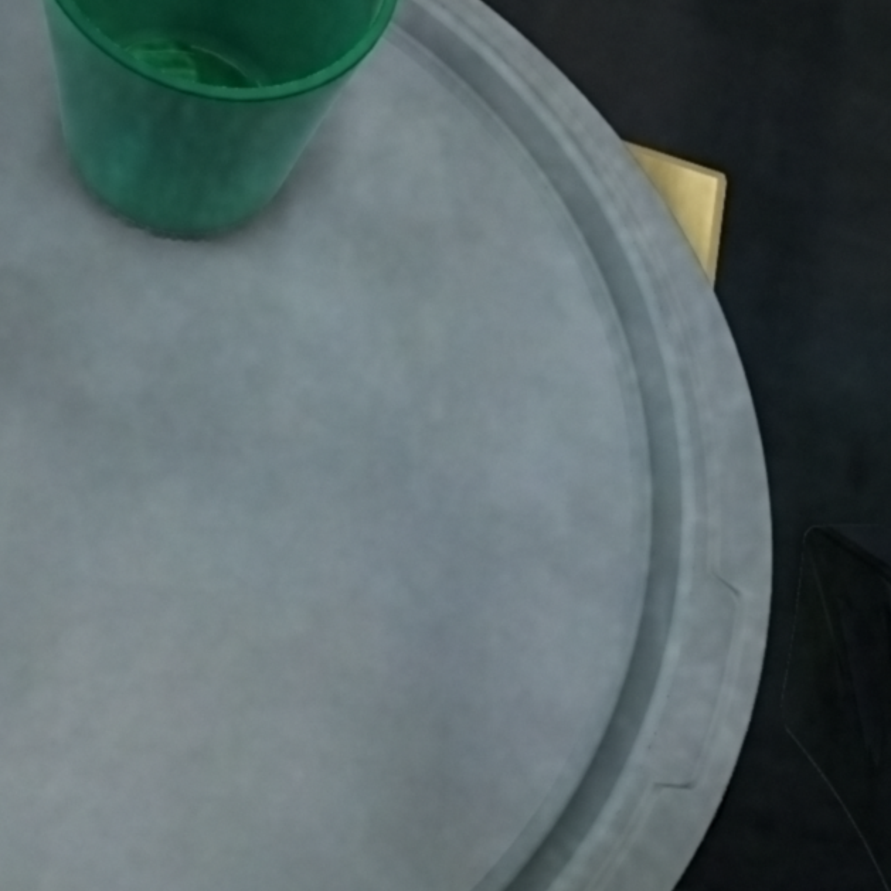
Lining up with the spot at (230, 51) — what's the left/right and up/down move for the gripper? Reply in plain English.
That's 3.7cm to the left and 4.4cm up.
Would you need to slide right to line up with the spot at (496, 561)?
Yes
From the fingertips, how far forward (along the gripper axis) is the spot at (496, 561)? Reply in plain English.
Approximately 17.2cm.
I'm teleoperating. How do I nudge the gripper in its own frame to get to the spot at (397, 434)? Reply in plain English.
You'd move 0.7cm to the right, 4.7cm down and 18.6cm forward.
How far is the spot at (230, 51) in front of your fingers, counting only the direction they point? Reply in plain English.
23.3cm from the fingertips.
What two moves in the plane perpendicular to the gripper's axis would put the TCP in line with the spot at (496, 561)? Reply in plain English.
The in-plane displacement from the gripper axis to the spot at (496, 561) amounts to 3.2cm to the right and 7.7cm down.
